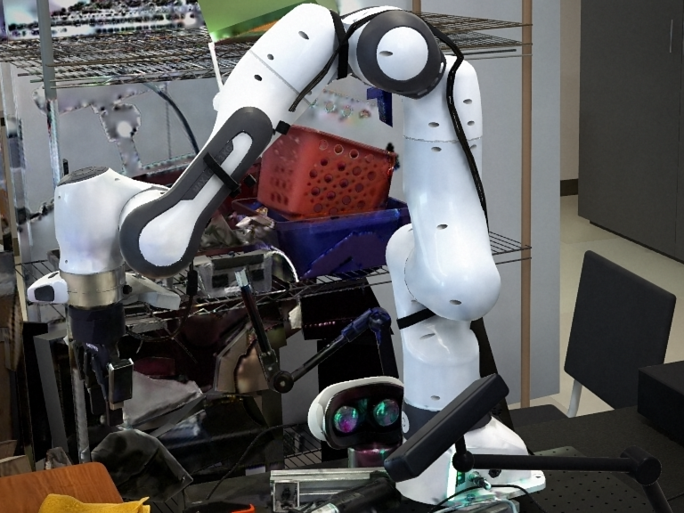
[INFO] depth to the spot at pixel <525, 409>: 3.04 m
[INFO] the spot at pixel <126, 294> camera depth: 1.75 m
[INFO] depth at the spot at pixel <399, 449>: 1.40 m
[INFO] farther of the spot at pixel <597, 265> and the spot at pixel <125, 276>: the spot at pixel <597, 265>
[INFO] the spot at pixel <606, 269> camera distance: 2.90 m
